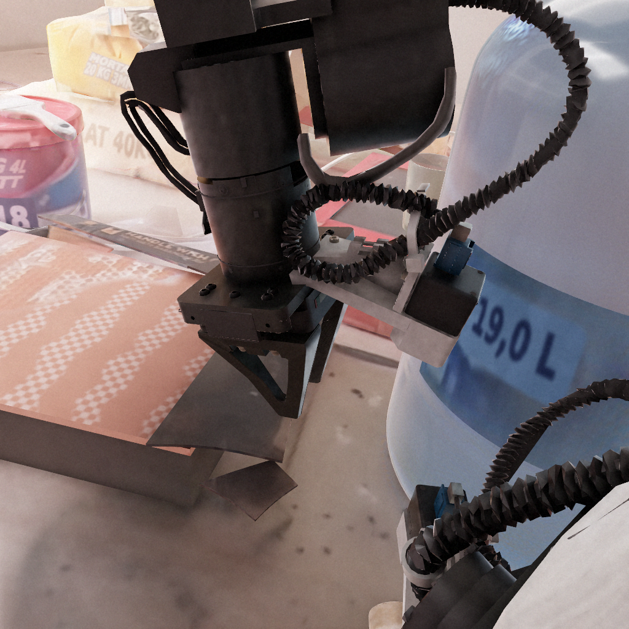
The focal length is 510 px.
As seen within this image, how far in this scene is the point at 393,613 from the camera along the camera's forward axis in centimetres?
33.3

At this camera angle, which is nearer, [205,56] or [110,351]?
[205,56]

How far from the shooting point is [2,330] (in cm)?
48.8

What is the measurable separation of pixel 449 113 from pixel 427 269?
69 millimetres

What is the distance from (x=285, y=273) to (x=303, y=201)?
4.2 centimetres

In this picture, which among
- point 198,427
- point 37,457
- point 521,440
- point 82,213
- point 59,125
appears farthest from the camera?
point 82,213

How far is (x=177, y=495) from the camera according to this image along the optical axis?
437mm

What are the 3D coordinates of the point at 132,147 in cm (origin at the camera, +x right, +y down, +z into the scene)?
(-34.3, -31.5, 96.8)

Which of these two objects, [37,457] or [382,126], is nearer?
[382,126]

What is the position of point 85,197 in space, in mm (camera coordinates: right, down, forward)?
(-344, -176, 770)

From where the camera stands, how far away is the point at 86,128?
3.291 feet

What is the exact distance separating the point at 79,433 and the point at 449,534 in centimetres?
36.6

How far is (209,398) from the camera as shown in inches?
16.82

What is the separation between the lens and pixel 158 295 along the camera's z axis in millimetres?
559

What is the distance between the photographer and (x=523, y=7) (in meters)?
0.236

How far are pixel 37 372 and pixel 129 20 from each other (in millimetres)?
843

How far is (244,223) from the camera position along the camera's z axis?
250 millimetres
